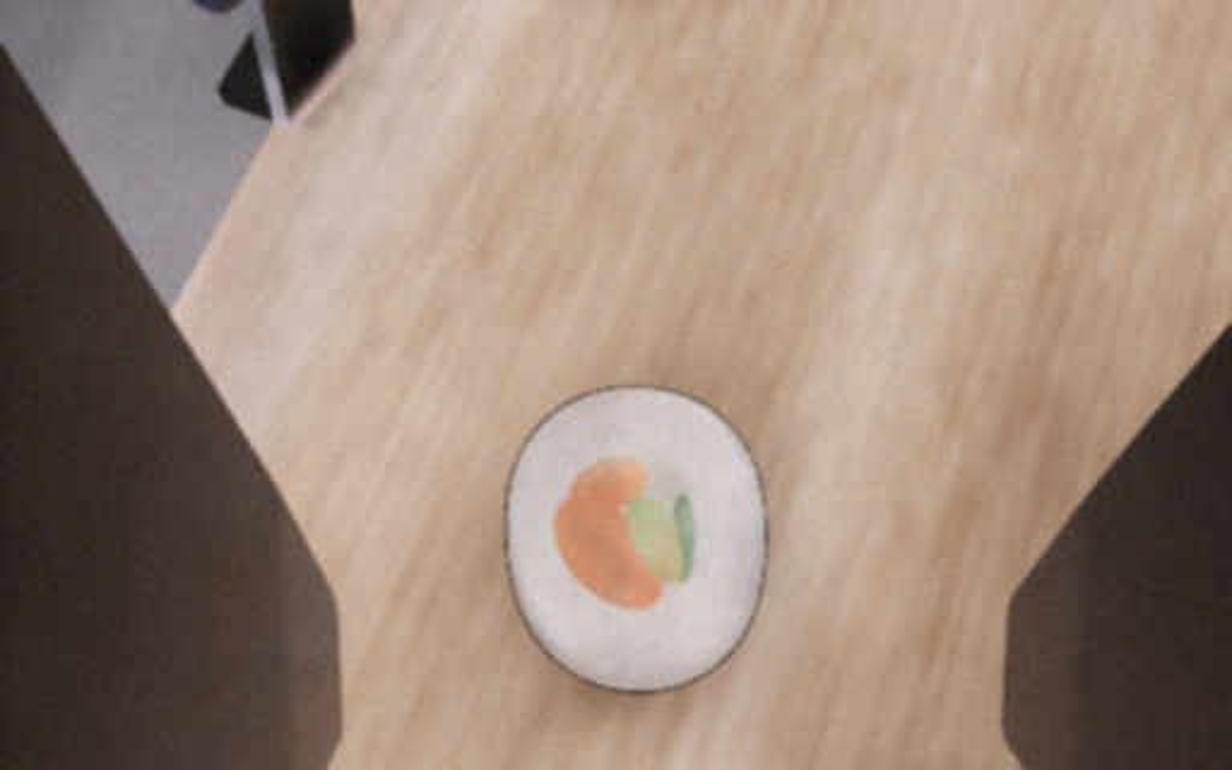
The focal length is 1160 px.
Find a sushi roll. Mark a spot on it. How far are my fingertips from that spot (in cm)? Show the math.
Where the fingertips would meet: at (672, 661), depth ≈ 9.2 cm
Sushi roll: at (655, 573), depth ≈ 13.8 cm
Forward = object depth - fingertip depth = 13.8 - 9.2 = 4.6 cm
Right of the fingertips ≈ 0.0 cm
Down from the fingertips ≈ 0.1 cm
Total distance = √(forward² + right² + down²) = √(4.6² + 0.0² + 0.1²) = 4.6 cm
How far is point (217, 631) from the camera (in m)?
0.07
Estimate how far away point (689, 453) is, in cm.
14.1
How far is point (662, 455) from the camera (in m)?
0.14
